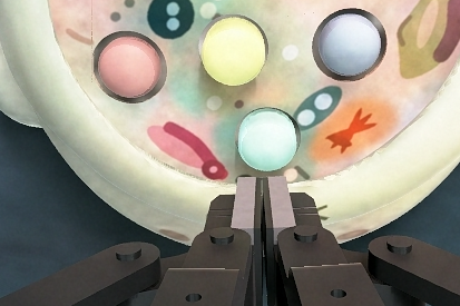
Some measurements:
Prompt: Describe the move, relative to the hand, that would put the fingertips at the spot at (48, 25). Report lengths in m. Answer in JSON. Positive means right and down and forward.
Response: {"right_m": -0.071, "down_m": -0.049, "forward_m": 0.047}

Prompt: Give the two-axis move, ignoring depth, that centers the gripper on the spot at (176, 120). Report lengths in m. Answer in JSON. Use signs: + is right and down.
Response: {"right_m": -0.031, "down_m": -0.015}

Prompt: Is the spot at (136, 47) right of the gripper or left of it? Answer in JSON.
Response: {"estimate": "left"}

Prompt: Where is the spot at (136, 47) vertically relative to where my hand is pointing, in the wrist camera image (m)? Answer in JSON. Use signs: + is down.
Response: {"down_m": -0.042}

